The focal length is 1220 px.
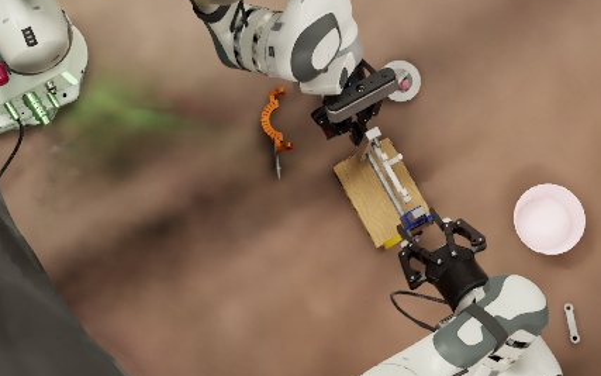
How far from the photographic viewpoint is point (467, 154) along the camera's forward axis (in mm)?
2127

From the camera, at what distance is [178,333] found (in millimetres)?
2045

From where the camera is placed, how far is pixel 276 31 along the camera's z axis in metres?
1.76

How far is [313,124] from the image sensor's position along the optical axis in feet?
6.97

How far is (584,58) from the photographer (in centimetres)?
216.8

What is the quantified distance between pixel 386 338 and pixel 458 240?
8.27 inches

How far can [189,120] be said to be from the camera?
211.5 cm

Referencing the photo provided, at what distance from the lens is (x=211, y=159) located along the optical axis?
2104 mm

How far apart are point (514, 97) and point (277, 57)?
0.56 metres

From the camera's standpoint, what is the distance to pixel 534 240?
82.73 inches

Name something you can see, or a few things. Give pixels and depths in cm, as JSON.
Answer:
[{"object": "bowl", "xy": [559, 213], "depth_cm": 211.2}]

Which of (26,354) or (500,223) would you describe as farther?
(500,223)

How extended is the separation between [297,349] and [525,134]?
547mm

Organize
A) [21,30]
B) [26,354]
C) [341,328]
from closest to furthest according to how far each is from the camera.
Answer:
[26,354], [21,30], [341,328]

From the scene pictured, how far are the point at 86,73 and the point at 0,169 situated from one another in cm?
22.3

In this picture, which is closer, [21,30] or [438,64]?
[21,30]

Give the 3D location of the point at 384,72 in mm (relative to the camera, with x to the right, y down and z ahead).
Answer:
(129, -177, 1871)

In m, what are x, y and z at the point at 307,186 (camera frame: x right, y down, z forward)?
(0.012, -0.002, 2.103)
